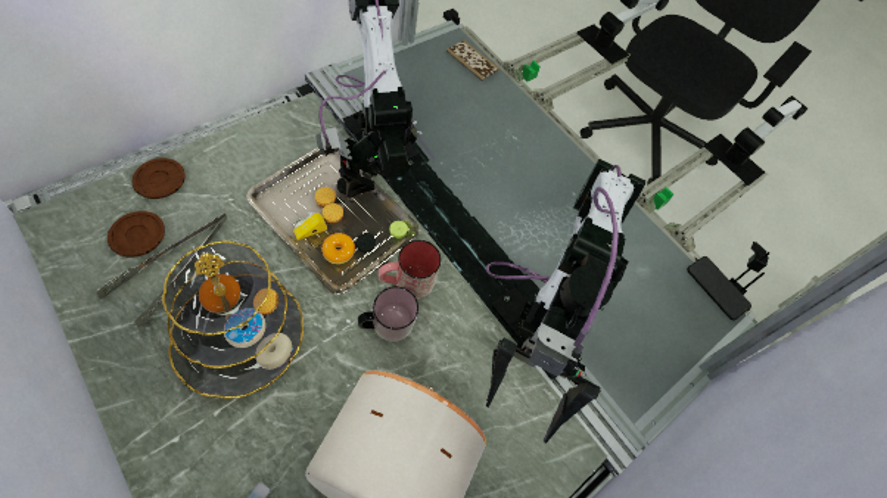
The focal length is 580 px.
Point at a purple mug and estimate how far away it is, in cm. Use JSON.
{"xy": [400, 304], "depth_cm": 122.9}
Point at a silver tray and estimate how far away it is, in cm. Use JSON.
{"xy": [293, 196], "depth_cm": 135.7}
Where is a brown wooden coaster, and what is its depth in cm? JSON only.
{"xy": [142, 227], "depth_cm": 125.2}
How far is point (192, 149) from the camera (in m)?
1.390
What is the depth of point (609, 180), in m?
1.000
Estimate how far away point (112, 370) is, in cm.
108.1
